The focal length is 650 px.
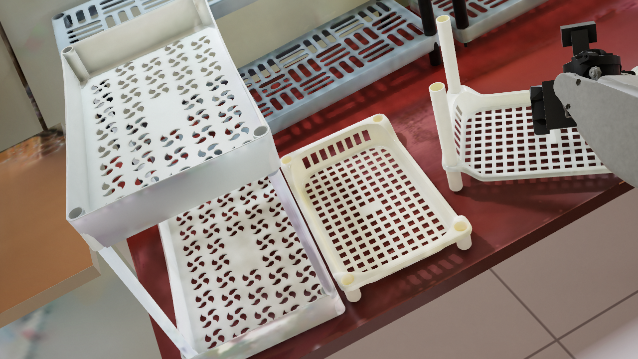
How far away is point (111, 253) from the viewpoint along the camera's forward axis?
0.662 m

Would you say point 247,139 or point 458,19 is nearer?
point 247,139

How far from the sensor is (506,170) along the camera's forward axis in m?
0.920

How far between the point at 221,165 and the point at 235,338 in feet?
0.873

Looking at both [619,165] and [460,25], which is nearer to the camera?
[619,165]

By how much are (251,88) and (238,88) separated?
0.418 meters

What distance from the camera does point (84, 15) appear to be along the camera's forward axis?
104.3cm

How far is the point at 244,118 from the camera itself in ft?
2.424

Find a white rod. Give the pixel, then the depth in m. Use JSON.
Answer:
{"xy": [448, 142], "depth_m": 0.872}

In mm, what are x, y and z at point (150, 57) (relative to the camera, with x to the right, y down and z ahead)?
(-231, -168, 900)

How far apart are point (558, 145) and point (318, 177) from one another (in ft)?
1.191

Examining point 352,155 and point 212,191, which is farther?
point 352,155

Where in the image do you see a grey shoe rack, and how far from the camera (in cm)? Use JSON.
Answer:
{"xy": [427, 24], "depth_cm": 111.9}

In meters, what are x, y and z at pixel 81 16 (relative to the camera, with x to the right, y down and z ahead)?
(-0.394, -0.271, 1.085)

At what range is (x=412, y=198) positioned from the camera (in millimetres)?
952

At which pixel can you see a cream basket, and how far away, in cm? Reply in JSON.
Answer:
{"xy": [445, 216], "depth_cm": 90.2}

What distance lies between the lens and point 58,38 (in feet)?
3.282

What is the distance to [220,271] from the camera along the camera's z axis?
95.4 cm

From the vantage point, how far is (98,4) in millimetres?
1063

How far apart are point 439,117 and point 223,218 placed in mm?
388
